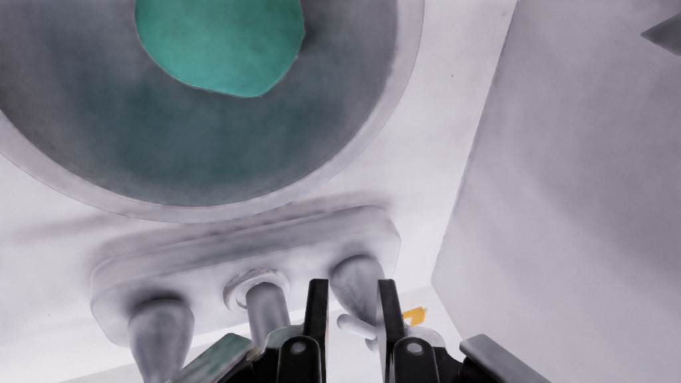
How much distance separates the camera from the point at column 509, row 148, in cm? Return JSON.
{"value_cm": 20.5}
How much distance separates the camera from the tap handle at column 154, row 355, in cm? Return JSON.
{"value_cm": 19.0}
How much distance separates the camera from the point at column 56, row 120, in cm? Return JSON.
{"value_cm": 17.3}
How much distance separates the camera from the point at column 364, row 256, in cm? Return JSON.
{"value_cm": 23.2}
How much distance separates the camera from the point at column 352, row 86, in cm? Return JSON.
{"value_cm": 20.6}
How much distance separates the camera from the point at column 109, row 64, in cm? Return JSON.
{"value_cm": 19.5}
